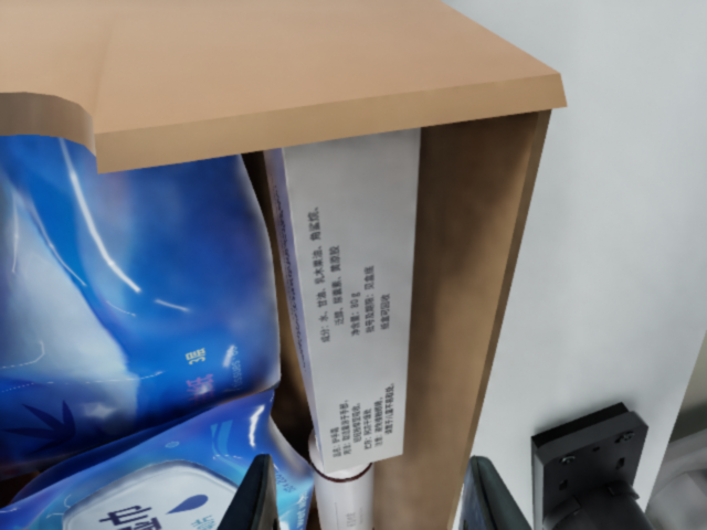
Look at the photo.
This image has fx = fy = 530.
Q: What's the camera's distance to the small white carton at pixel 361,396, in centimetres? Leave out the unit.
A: 14.8
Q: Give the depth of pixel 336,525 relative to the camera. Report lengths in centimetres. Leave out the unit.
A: 27.5
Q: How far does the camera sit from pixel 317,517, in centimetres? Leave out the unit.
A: 30.8
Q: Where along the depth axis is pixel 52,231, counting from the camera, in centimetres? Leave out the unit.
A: 10.3
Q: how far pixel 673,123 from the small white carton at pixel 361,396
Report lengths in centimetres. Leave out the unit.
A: 16.0
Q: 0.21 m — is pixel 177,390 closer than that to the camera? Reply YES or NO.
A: YES
